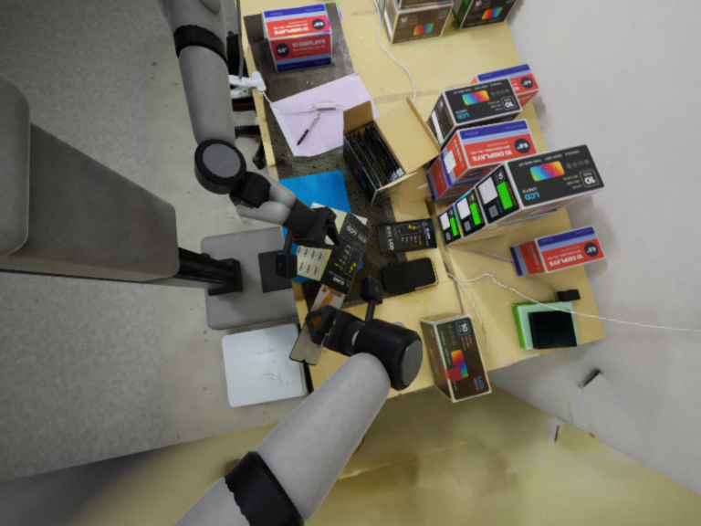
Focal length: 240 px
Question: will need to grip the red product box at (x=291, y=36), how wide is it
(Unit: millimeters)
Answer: approx. 179 millimetres

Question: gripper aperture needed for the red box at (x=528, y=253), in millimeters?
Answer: approx. 91 millimetres

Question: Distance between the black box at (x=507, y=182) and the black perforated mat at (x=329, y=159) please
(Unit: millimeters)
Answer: approx. 475 millimetres

